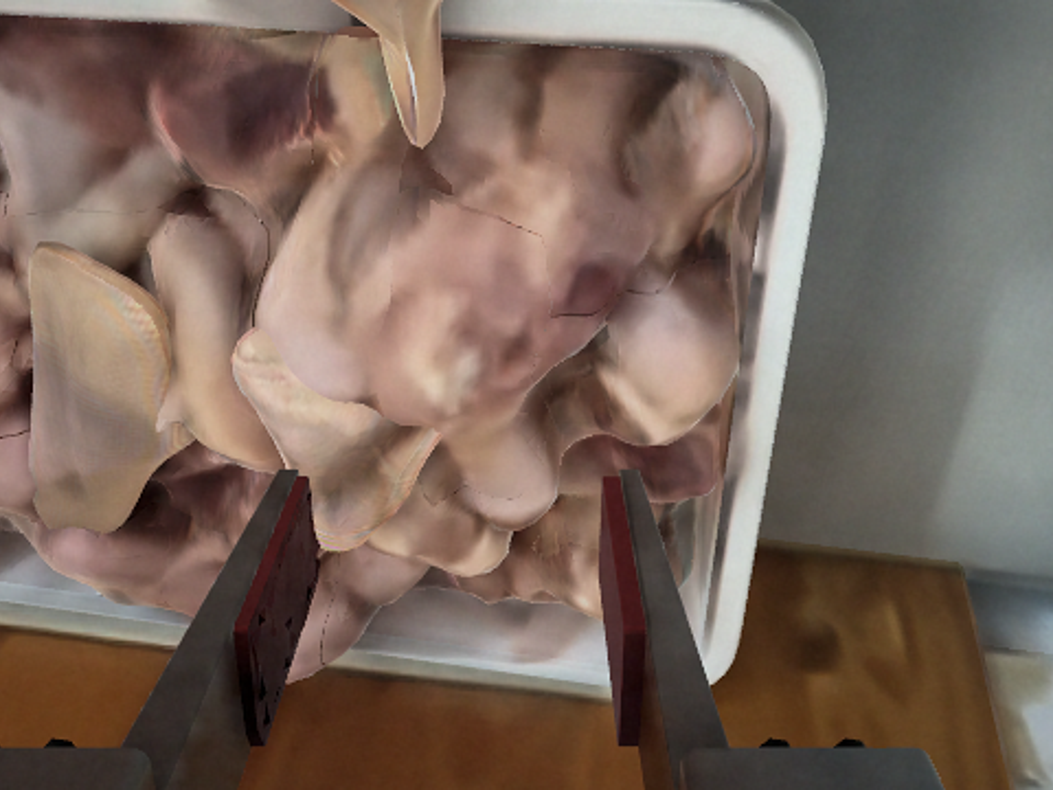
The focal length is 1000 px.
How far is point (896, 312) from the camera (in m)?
0.392
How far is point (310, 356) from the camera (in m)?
0.283
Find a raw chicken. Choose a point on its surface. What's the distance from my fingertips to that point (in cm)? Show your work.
Where the fingertips would meet: at (460, 526), depth ≈ 17.8 cm
Raw chicken: at (77, 297), depth ≈ 29.4 cm
Ahead = object depth - fingertip depth = 29.4 - 17.8 = 11.6 cm
Right of the fingertips ≈ -12.0 cm
Down from the fingertips ≈ -5.2 cm
Total distance = sqrt(ahead^2 + right^2 + down^2) = sqrt(11.6^2 + (-12.0)^2 + (-5.2)^2) = 17.5 cm
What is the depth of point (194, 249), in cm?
31.2
